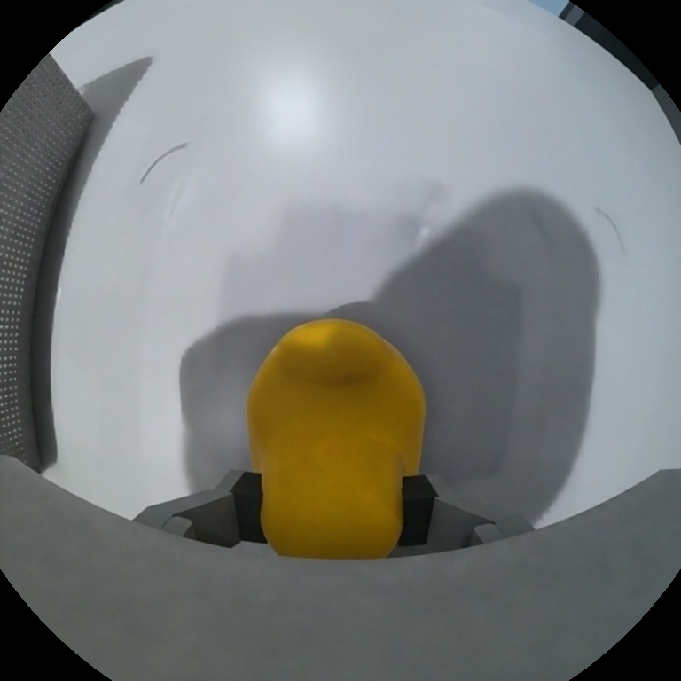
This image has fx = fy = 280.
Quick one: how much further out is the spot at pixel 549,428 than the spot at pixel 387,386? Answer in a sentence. The spot at pixel 549,428 is farther by 1.6 inches.
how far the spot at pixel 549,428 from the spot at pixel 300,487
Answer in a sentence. That's roughly 5.6 inches.
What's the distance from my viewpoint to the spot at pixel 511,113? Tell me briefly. 4.9 inches, roughly.
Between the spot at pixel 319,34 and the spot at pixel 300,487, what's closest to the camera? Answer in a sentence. The nearer one is the spot at pixel 300,487.
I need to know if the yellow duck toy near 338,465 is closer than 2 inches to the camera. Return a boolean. False
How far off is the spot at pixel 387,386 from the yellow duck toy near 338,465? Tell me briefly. Roughly 1.2 inches.
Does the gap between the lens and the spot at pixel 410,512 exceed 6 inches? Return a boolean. False
